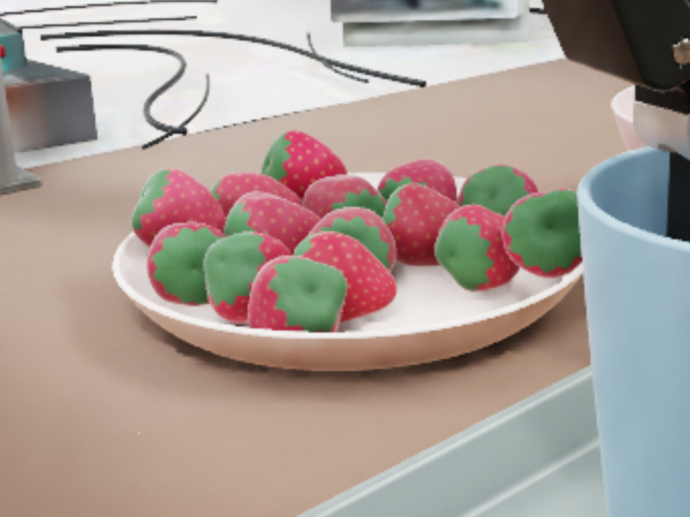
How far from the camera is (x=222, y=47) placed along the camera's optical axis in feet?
3.461

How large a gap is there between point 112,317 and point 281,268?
0.315 feet

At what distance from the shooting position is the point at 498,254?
52.6 cm

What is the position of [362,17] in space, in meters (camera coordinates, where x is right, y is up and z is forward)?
(0.013, 0.172, 1.018)

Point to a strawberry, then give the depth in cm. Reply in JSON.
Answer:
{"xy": [486, 264], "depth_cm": 52.5}

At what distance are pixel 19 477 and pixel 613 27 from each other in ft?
0.854

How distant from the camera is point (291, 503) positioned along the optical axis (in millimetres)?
404

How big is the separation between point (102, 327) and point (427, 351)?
133 mm

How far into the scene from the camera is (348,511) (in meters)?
0.362

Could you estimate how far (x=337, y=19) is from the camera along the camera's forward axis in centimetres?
101.9

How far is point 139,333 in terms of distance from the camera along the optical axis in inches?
20.84

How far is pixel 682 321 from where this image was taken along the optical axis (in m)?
0.258

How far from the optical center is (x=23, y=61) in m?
0.831

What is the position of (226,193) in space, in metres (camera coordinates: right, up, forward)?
(-0.048, 0.026, 0.579)
